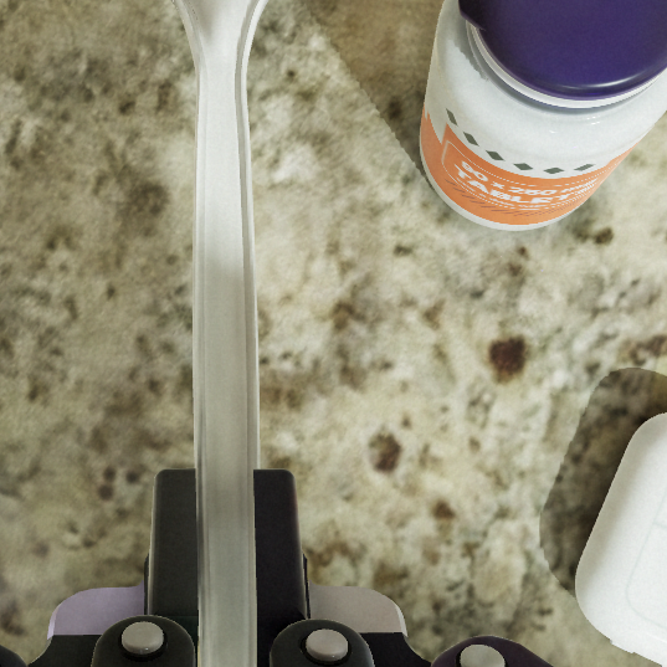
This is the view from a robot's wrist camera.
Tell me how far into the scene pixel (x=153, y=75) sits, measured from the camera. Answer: ~30.8 centimeters.
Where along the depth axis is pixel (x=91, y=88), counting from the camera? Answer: ~30.8 centimeters.
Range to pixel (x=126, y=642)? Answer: ~12.5 centimeters.
